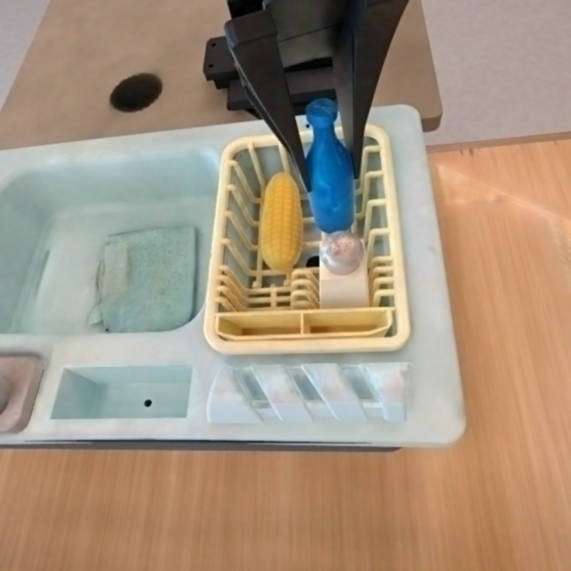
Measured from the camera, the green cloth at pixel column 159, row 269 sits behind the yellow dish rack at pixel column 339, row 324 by 6.5cm.
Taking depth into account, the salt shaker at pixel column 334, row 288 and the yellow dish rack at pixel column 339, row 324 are 4.3cm apart.
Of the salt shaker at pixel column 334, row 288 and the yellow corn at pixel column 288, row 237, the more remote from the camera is the yellow corn.
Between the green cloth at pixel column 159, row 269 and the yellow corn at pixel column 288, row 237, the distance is 12.1cm.
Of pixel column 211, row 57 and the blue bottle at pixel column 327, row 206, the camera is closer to the blue bottle at pixel column 327, row 206.
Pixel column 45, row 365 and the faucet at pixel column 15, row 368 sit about 1.8cm from each other.
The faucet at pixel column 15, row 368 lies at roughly 28.2cm from the camera.
